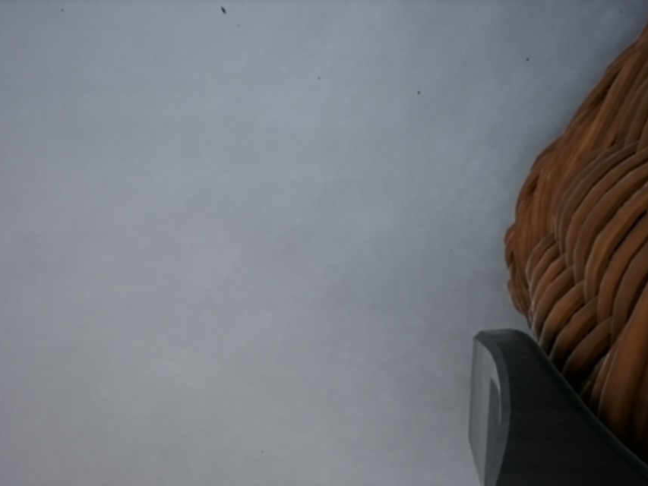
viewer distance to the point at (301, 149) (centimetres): 15
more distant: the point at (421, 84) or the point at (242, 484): point at (242, 484)
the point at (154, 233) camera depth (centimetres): 15
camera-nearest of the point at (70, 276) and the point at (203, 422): point at (70, 276)
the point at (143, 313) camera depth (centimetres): 15
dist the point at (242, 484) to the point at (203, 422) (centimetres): 2
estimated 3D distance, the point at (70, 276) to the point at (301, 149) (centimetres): 6
